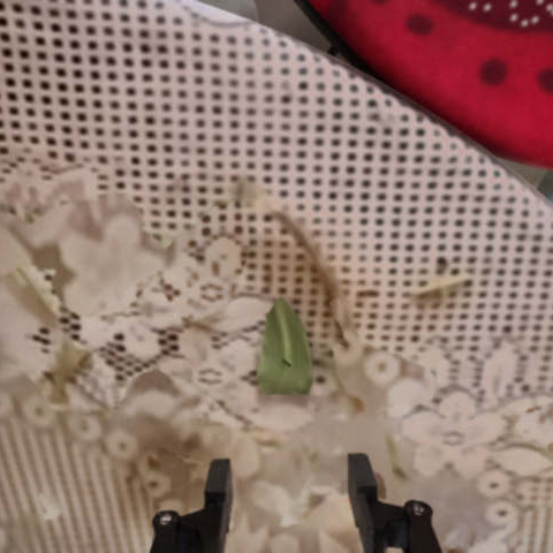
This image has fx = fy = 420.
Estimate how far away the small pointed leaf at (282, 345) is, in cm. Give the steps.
True size ≈ 2.6 cm
Edges: (262, 345), (308, 345)
Apparent size = 308 - 262 = 46 px
Distance from the camera = focal length × true size / apparent size = 420 × 2.6 / 46 = 23.7 cm
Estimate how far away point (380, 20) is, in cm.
19.8
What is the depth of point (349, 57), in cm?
22.5
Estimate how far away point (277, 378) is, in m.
0.240
